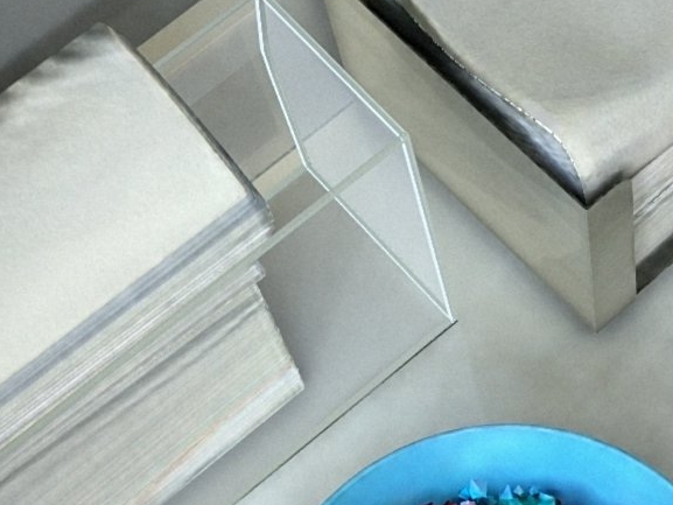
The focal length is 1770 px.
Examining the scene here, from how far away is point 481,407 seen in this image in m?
0.71

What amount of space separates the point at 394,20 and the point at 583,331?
0.493 ft

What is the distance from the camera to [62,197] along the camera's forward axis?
56.6 cm

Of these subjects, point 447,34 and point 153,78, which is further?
point 447,34

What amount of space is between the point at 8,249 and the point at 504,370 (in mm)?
238

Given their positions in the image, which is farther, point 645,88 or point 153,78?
point 645,88

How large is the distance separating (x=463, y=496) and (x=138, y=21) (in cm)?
21.9

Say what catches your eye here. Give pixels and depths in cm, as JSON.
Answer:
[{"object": "napkin holder", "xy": [364, 292], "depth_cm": 65.7}]

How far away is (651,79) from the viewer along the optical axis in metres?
0.63

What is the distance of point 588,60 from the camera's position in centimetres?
64.0

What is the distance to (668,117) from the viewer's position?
64.0 centimetres

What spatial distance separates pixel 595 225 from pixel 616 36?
0.231ft

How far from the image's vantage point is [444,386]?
2.363 feet

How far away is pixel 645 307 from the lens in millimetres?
721

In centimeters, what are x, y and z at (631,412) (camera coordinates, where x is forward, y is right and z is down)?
(70.2, 11.8, 6.4)

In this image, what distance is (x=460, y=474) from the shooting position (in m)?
0.65

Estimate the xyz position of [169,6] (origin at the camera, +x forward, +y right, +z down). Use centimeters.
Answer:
(68.8, -6.4, -9.5)
